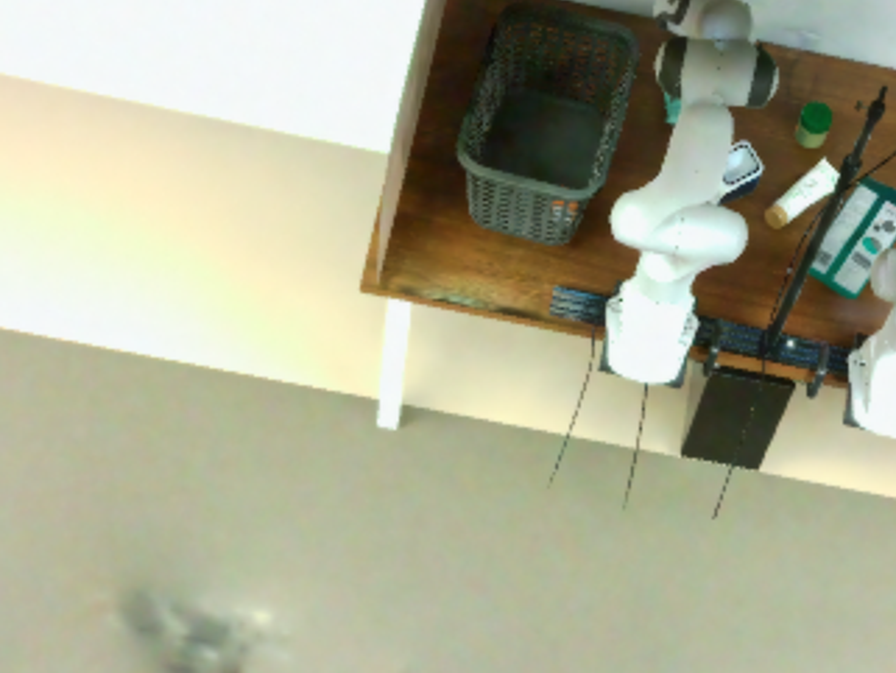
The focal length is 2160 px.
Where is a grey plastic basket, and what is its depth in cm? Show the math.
Position in the image: (506, 191)
Opposite edges: (510, 234), (574, 11)
Apparent size = √((574 - 510)² + (234 - 11)²) = 232 px
Real size ≈ 47.1 cm
Distance = focal length · real size / apparent size = 2160 · 47.1 / 232 = 438.5 cm
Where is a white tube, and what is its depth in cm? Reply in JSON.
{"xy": [822, 185], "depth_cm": 456.4}
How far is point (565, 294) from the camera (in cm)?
436.7
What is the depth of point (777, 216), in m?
4.485
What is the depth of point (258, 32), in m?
5.065
